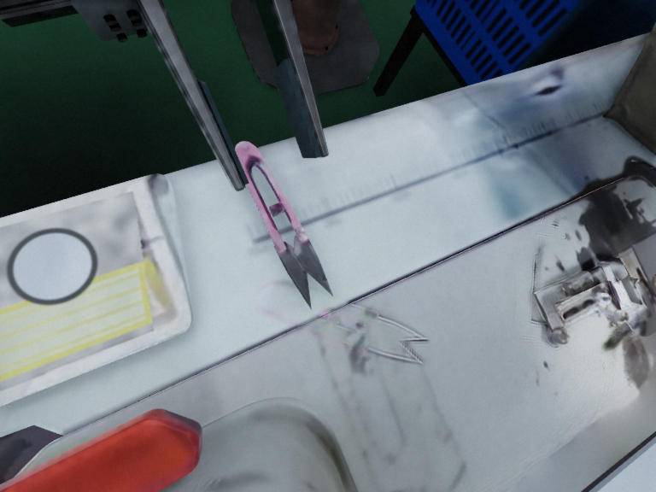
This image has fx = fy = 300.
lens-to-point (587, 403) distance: 211 millimetres.
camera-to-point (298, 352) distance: 175 millimetres.
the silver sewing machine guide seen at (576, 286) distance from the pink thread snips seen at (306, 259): 194 millimetres.
